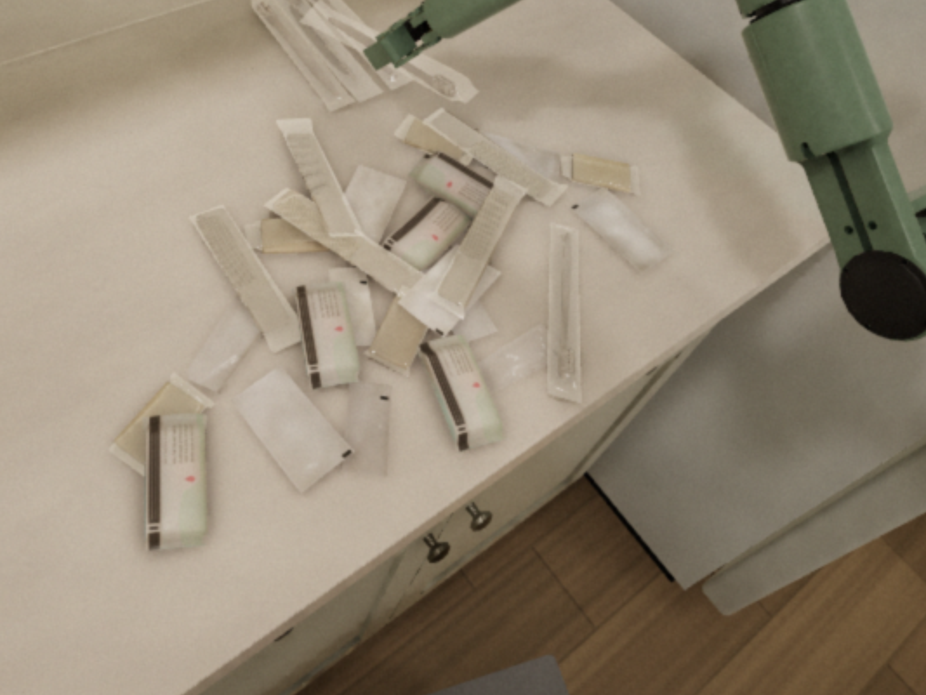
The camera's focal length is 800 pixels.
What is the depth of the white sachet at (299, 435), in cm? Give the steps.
Real span ≈ 9.2 cm
Endpoints: (257, 381), (327, 472)
Span in pixels = √((327 - 257)² + (472 - 381)²) = 115 px
Distance = focal length · real span / span in pixels = 800 · 9.2 / 115 = 64.0 cm
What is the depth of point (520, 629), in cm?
141.2
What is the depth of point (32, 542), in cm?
54.1
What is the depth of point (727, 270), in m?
0.760
